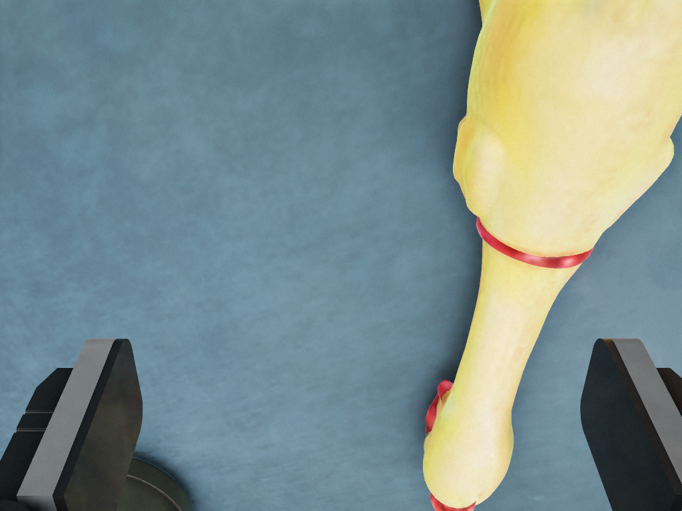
range to the yellow rubber chicken at (537, 159) (mm): 233
point-to-point distance point (5, 498)–the dark green dish at (146, 470) (mm): 284
the dark green dish at (146, 470) depth (from camera) (mm): 378
camera proximity point (373, 507) vs point (24, 13): point (24, 13)
range to point (151, 223) (mm): 322
spatial distance point (338, 410) to the yellow rubber chicken at (537, 159) (mm): 180
camera-to-point (318, 78) distance (mm): 286
sensor-to-point (338, 410) distance (mm): 364
